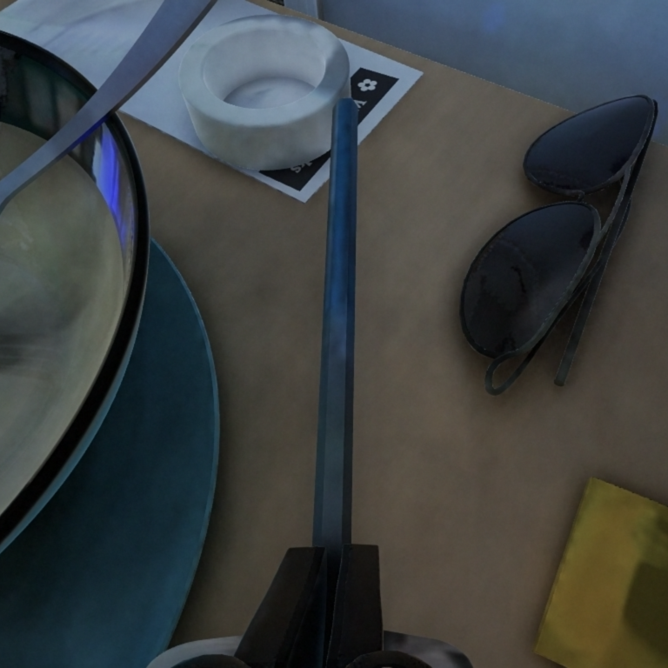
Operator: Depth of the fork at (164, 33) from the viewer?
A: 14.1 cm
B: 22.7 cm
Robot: A: 14.1 cm
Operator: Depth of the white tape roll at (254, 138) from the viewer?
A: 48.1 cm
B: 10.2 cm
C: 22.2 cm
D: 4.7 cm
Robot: C: 22.2 cm
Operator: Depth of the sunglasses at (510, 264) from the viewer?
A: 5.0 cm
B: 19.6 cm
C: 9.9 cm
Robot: B: 19.6 cm
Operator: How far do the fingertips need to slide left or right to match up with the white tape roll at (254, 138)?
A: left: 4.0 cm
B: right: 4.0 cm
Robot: A: left: 4.0 cm
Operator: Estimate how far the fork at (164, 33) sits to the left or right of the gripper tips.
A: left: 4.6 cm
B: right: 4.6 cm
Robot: A: left: 4.6 cm
